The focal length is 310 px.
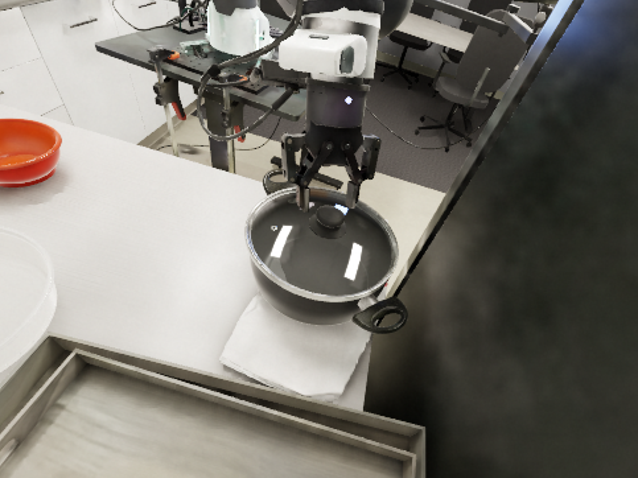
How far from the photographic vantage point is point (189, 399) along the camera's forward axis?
0.367 metres

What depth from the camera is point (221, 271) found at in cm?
56.9

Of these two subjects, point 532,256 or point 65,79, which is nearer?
point 532,256

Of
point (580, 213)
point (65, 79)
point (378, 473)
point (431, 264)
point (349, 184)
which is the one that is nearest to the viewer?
point (580, 213)

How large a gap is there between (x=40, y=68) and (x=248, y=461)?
180.6 cm

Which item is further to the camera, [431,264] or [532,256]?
[431,264]

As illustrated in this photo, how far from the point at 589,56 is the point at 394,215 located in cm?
198.9

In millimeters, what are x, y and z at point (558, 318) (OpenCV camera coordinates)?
(182, 61, 212)

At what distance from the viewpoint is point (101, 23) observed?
5.541 ft

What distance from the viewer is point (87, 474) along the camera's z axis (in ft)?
1.011

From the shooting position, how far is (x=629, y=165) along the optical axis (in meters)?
0.196

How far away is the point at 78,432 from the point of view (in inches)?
13.10

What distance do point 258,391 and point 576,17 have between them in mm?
539

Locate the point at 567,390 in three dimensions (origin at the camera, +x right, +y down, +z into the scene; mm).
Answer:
(168, 102, 183)

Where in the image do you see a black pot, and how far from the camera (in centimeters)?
(365,317), 41.5 centimeters

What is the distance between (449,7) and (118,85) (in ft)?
5.736

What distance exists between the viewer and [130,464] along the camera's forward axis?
317mm

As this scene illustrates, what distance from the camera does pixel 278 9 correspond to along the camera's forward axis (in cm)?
145.6
